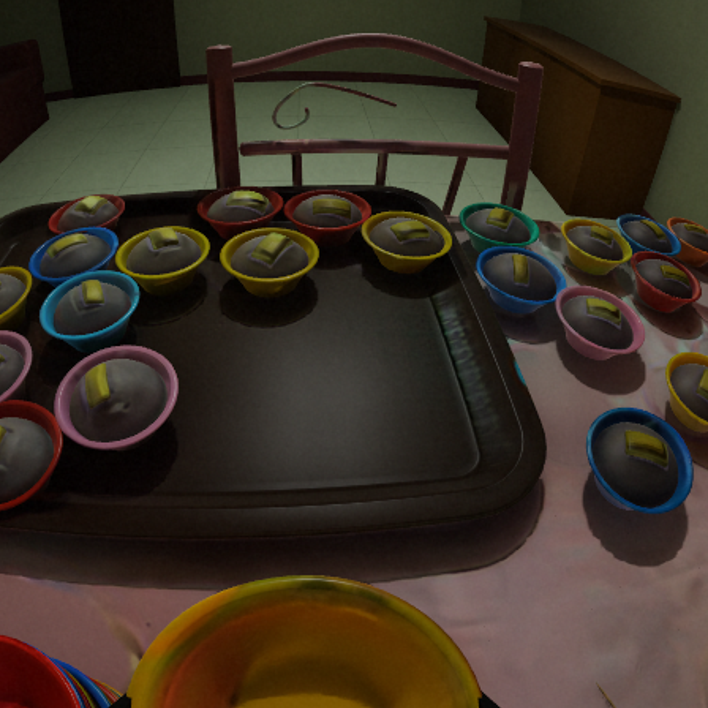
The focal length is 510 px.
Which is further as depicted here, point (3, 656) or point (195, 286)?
point (195, 286)

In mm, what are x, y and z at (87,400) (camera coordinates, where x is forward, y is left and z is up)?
(259, 148, -27)

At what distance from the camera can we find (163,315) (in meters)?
0.369

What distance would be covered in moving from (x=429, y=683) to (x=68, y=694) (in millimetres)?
111

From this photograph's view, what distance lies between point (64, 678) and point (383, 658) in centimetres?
10.4

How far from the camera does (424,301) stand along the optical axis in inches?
15.70

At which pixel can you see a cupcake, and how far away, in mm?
(22, 449), 237 mm

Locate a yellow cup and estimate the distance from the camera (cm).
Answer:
[691,419], 30.9 cm

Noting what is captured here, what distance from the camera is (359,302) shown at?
1.288ft

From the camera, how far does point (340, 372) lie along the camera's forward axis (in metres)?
0.340

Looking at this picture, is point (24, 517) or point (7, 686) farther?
point (24, 517)

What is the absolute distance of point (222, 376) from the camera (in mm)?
330

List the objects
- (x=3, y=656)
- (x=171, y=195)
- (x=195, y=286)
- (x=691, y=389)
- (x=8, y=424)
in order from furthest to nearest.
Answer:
(x=171, y=195), (x=195, y=286), (x=691, y=389), (x=8, y=424), (x=3, y=656)

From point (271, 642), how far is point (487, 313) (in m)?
0.291

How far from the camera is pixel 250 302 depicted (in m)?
0.385

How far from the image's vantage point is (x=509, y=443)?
0.943 ft

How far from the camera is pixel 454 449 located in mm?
301

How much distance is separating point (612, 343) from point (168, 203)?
1.348 ft

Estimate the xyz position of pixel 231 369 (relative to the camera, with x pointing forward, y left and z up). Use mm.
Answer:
(335, 82, -10)
